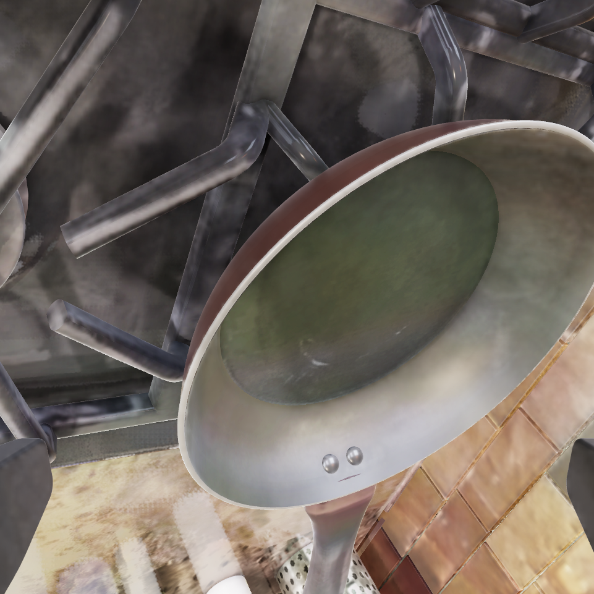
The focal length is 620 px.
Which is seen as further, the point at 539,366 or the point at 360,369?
the point at 539,366

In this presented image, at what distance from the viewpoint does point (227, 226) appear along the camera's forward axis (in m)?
0.249

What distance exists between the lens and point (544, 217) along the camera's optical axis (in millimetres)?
276

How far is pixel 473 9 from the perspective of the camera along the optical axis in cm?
23.3

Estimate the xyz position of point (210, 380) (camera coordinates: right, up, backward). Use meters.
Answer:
(-0.035, -0.034, -0.251)

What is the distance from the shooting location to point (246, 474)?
27.6 cm

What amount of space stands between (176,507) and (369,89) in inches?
12.39

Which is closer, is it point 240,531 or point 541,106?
point 541,106

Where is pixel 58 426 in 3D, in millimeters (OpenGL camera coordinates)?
(-108, -58, -280)

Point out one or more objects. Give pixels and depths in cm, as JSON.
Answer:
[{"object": "frying pan", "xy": [463, 240], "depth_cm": 28.2}, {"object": "stovetop", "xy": [217, 220], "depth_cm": 24.5}]

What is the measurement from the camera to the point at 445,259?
0.285m

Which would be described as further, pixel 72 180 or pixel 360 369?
pixel 360 369

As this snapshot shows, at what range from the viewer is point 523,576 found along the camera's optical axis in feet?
1.647

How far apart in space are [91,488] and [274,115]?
0.890 feet

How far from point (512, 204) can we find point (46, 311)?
219 millimetres

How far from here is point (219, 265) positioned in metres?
0.260

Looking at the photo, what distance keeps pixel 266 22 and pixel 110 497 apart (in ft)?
1.020

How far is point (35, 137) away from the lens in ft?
0.547
